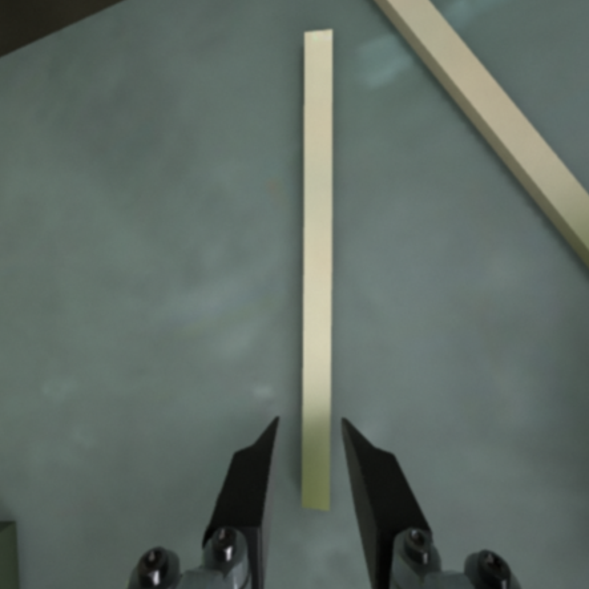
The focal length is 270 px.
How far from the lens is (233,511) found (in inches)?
2.54

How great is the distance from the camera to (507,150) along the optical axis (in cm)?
12.8

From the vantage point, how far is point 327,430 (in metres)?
0.134

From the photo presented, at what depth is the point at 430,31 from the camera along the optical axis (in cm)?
13.6

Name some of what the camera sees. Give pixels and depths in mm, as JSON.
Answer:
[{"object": "pale wooden slat", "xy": [317, 480], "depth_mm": 134}]

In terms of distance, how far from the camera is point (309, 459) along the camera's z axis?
0.444ft

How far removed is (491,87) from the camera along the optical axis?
0.426 ft

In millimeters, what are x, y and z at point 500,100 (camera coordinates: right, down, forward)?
(99, -91, 129)

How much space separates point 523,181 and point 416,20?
9.5cm

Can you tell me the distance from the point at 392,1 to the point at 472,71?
0.053 metres

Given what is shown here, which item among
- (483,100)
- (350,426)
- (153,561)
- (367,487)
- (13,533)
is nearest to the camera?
(153,561)

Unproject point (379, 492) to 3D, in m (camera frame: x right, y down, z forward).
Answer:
(0.023, 0.054, 0.069)

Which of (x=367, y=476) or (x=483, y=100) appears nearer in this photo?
(x=367, y=476)

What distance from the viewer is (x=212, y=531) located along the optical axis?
60 millimetres

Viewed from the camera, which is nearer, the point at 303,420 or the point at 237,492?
the point at 237,492

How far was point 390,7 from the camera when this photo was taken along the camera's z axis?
0.140m

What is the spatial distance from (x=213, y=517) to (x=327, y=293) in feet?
0.326

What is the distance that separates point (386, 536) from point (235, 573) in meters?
0.034
